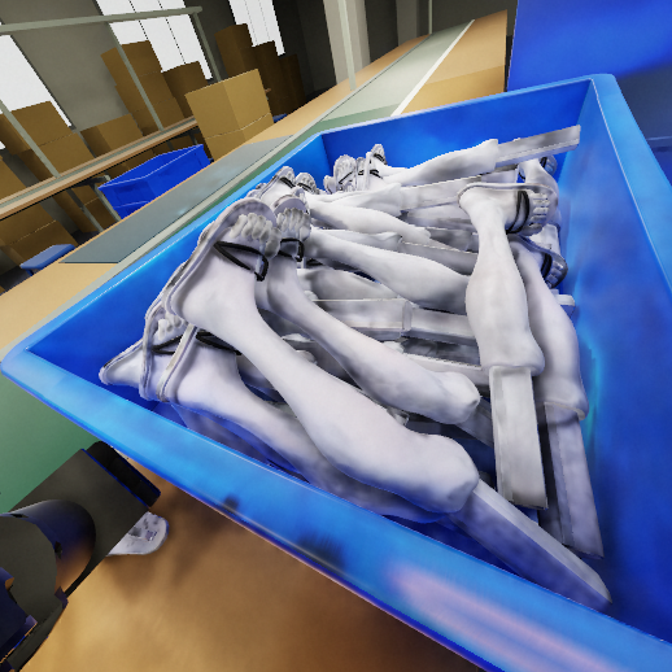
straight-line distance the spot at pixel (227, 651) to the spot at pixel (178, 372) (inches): 7.6
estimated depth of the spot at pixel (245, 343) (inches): 6.5
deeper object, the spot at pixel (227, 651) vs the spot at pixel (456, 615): spot at pixel (227, 651)
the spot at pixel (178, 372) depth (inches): 7.9
